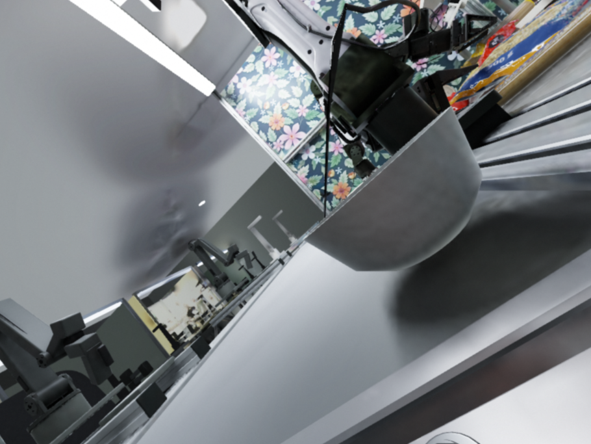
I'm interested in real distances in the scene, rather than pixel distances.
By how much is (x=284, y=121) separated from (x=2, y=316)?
1192 mm

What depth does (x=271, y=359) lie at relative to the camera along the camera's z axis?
0.167 meters

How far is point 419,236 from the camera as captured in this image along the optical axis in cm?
7.9

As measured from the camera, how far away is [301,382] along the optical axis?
11.1 centimetres

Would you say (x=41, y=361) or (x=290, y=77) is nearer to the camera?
(x=41, y=361)

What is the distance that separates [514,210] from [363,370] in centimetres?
8.6

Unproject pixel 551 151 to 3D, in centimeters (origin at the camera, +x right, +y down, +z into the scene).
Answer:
(11.3, -3.1, 10.9)

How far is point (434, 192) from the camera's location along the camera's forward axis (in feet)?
0.247

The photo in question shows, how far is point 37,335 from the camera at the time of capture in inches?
17.39

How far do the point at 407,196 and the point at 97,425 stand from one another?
1636 mm

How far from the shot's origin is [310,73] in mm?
422

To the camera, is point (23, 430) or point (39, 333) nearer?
point (39, 333)

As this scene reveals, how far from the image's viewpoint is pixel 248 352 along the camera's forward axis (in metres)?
0.232

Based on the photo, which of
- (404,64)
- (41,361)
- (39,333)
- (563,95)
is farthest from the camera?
(39,333)

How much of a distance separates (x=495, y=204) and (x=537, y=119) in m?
0.074

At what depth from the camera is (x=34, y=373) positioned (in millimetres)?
459

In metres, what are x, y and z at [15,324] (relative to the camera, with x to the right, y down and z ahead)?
(-0.539, 0.196, 0.440)
